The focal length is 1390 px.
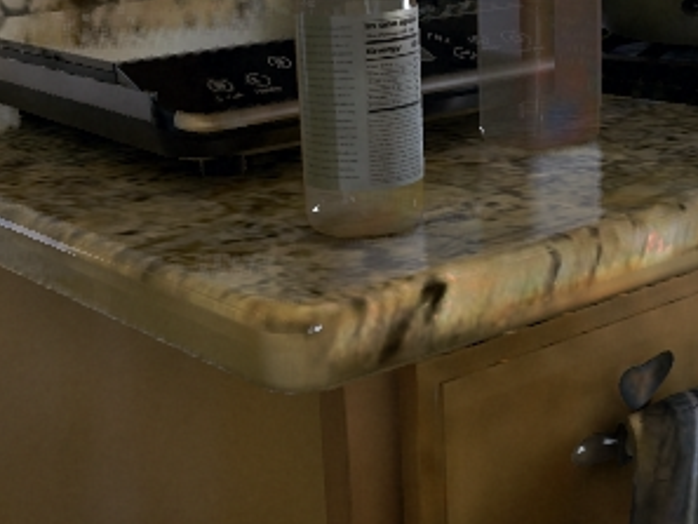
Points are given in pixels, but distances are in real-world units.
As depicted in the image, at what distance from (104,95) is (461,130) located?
0.22 metres

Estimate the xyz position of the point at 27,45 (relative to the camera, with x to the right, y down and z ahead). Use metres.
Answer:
(-0.197, -0.132, 0.841)

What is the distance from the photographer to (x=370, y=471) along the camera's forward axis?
2.007ft

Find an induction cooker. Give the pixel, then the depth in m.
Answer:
[240,69], 0.758 m

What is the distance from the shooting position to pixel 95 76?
0.77m

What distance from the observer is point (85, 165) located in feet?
2.62

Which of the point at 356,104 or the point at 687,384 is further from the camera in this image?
the point at 687,384

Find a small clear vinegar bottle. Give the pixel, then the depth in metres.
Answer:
(367,48), 0.591 metres

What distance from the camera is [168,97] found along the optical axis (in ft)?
2.36

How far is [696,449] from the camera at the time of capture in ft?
2.19

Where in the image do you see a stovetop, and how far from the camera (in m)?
(649,64), 0.908 m

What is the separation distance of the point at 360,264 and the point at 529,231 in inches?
3.31

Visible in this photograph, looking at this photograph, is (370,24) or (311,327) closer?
(311,327)

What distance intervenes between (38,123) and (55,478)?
0.789 ft

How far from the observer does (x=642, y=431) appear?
2.155 feet

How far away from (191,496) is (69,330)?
14.1 cm

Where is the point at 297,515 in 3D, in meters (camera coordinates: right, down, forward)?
(-0.024, 0.120, 0.654)

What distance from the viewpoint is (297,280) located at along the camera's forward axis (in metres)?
0.56

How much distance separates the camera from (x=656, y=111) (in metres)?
0.86
